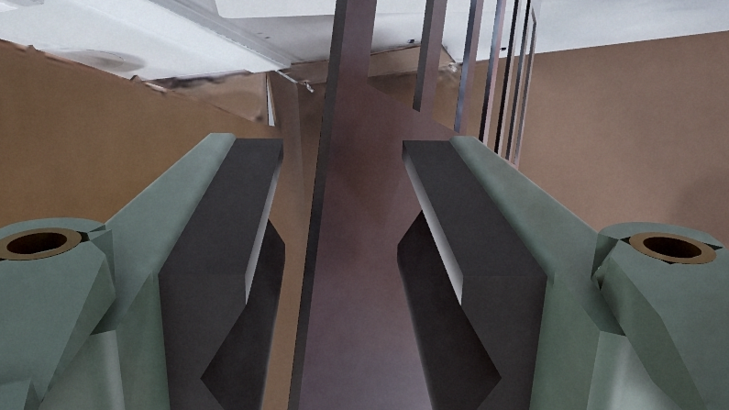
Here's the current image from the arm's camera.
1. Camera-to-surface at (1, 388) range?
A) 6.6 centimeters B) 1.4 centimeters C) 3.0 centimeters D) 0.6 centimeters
C
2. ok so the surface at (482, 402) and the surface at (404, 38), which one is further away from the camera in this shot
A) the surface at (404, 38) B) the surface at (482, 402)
A
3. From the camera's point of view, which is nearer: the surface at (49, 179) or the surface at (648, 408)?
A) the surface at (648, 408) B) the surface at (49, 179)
A
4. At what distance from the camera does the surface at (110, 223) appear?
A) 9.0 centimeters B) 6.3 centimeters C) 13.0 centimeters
B
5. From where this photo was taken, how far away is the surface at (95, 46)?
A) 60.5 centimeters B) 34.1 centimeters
A
